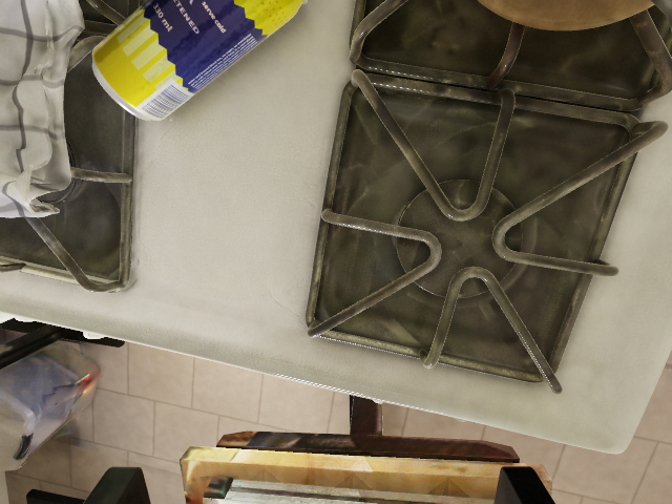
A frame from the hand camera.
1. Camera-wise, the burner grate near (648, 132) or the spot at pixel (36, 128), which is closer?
The burner grate near (648, 132).
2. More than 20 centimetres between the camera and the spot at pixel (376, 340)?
Yes.
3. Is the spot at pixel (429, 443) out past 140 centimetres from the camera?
No.
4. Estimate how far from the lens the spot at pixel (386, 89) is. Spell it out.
Twenty-five centimetres.
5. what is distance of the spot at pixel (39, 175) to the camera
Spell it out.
Twenty-five centimetres.
